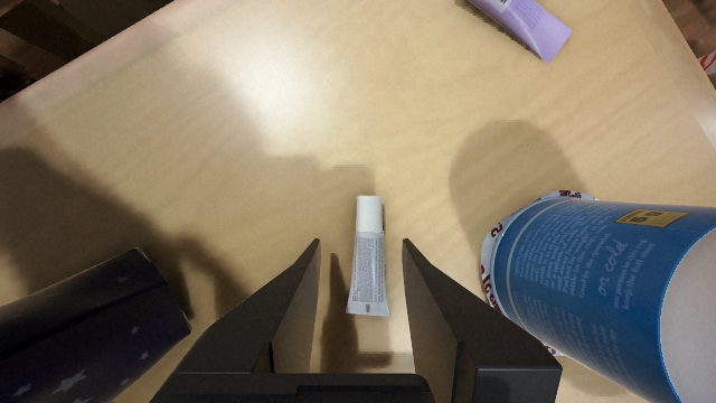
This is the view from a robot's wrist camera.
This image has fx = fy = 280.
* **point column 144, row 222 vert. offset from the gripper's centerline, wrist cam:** 0.7cm up
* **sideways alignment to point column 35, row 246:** 18.4cm left
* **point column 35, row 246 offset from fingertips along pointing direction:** 1.4cm
